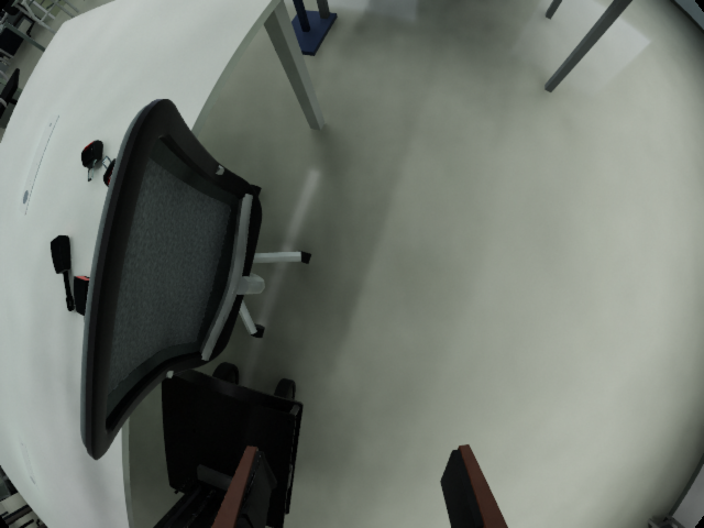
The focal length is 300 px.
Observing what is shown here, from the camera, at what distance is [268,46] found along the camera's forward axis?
120.8 centimetres

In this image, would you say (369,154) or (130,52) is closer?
(130,52)

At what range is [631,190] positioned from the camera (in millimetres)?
1037

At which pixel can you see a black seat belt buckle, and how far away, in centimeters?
[61,266], 40.7 centimeters

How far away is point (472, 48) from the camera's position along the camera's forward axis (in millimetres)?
1130

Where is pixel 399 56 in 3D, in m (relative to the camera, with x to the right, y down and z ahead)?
(0.225, -0.974, 1.154)

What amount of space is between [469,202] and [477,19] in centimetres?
111.3

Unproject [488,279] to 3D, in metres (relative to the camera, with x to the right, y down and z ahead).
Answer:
(0.539, 0.063, 1.088)

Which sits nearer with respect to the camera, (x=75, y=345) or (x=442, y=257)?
(x=75, y=345)

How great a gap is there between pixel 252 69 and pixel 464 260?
52.53 inches

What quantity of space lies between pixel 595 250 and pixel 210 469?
5.867 ft

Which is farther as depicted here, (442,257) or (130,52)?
(442,257)

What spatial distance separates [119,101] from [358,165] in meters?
0.883

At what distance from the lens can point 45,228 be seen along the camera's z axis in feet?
1.468

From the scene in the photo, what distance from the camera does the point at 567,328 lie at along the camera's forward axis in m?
1.049

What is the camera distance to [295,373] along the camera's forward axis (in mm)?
1130

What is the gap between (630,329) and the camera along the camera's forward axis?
1.013m

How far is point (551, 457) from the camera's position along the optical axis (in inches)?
40.11
